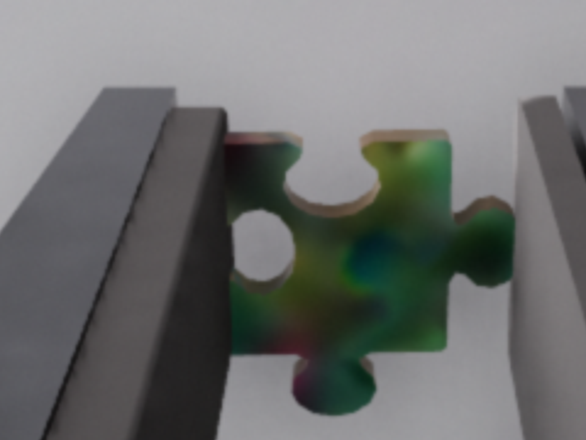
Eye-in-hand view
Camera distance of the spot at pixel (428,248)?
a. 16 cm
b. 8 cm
b

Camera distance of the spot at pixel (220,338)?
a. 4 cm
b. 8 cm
b

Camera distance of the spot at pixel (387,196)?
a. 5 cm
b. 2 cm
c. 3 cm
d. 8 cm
d

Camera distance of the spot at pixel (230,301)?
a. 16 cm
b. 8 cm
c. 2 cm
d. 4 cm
b

